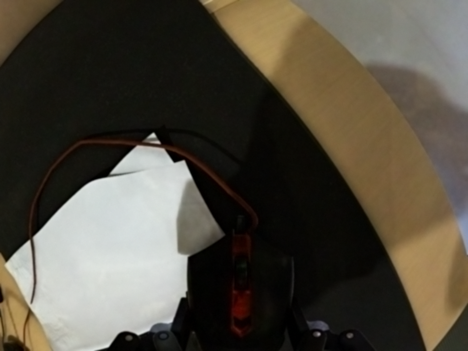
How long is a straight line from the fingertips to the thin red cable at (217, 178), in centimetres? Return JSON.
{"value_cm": 9.3}

